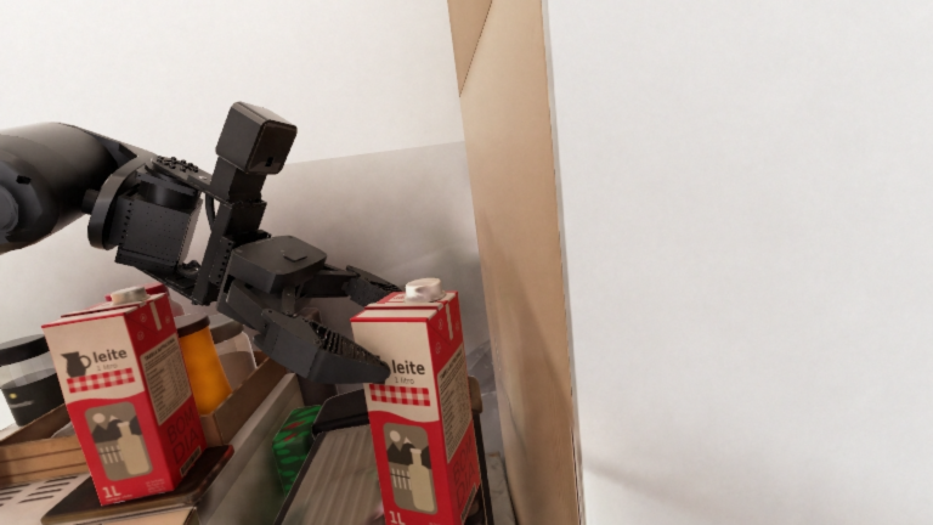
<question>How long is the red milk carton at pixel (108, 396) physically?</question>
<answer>Approximately 8.0 inches.</answer>
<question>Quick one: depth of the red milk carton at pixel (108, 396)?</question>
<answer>Approximately 14.1 inches.</answer>
